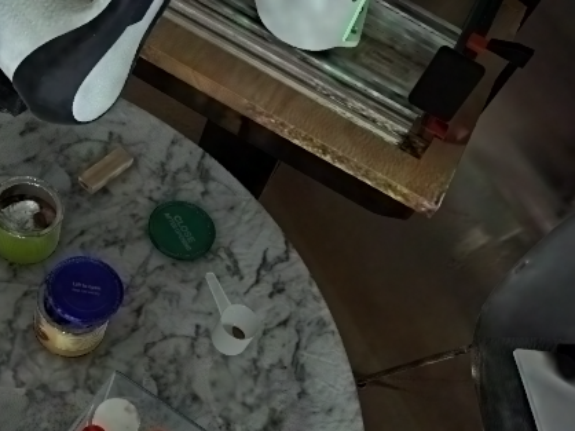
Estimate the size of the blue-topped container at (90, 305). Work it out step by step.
Real span ≈ 8.6 cm
Edge pixels: (47, 290), (123, 290)
Apparent span = 123 − 47 = 76 px
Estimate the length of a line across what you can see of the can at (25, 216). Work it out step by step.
Real span ≈ 10.5 cm
Edge pixels: (17, 264), (32, 176)
Apparent span = √((32 − 17)² + (264 − 176)²) = 89 px
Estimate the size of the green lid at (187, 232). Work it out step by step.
Real span ≈ 8.8 cm
Edge pixels: (148, 219), (214, 241)
Apparent span = √((214 − 148)² + (241 − 219)²) = 70 px
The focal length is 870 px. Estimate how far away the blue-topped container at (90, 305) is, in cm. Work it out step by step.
Distance from the camera = focal length × real span ÷ apparent span = 870 × 8.6 ÷ 76 = 98.4 cm
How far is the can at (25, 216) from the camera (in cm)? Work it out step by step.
Distance from the camera = focal length × real span ÷ apparent span = 870 × 10.5 ÷ 89 = 102.6 cm
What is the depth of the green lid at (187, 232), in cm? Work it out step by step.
Distance from the camera = focal length × real span ÷ apparent span = 870 × 8.8 ÷ 70 = 109.4 cm
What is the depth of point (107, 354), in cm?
100.8
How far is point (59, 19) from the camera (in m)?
0.696
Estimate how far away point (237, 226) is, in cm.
112.9
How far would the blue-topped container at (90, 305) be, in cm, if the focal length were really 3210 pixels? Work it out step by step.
Distance from the camera = focal length × real span ÷ apparent span = 3210 × 8.6 ÷ 76 = 363.2 cm
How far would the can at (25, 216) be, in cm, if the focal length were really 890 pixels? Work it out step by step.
Distance from the camera = focal length × real span ÷ apparent span = 890 × 10.5 ÷ 89 = 105.0 cm
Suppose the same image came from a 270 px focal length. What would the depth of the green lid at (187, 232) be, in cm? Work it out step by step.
Distance from the camera = focal length × real span ÷ apparent span = 270 × 8.8 ÷ 70 = 33.9 cm
